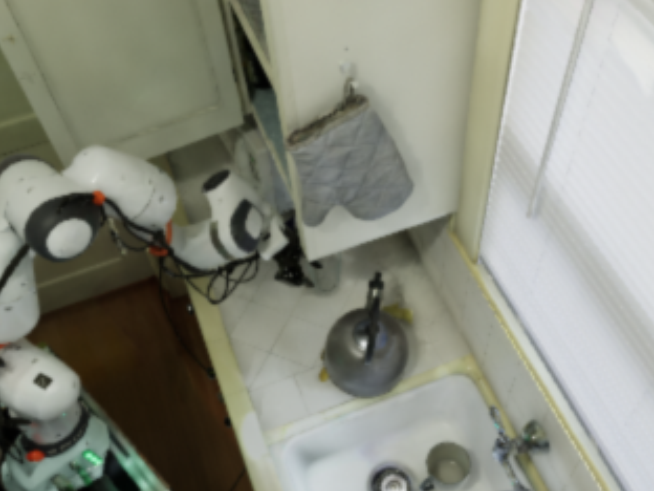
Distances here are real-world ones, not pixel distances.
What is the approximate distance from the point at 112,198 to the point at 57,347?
1829 millimetres

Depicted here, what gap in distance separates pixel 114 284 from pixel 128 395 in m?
0.463

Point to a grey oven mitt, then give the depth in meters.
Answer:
[346,152], 1.194 meters

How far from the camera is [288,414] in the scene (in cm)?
166.2

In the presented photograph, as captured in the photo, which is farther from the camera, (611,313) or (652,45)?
(611,313)

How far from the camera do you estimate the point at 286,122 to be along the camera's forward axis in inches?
46.60

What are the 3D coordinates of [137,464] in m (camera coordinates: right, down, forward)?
(-0.394, 0.456, 1.572)

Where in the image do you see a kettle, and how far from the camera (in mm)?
(344, 370), 1605 mm

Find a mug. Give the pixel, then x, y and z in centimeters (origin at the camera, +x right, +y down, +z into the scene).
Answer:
(451,471), at (29.1, 52.5, 172.7)

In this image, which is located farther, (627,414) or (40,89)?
(40,89)

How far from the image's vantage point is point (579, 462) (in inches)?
51.86

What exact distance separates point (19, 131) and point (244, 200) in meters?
1.104

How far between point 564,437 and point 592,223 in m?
0.496

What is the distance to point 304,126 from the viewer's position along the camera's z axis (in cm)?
117.0

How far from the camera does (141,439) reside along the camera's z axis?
261.8 cm

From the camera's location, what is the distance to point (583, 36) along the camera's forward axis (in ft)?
2.952

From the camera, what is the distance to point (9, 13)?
1319mm

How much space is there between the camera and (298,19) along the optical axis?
3.437ft

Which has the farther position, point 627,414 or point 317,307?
point 317,307

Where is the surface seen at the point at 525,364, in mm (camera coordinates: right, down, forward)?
(380, 227, 1420)
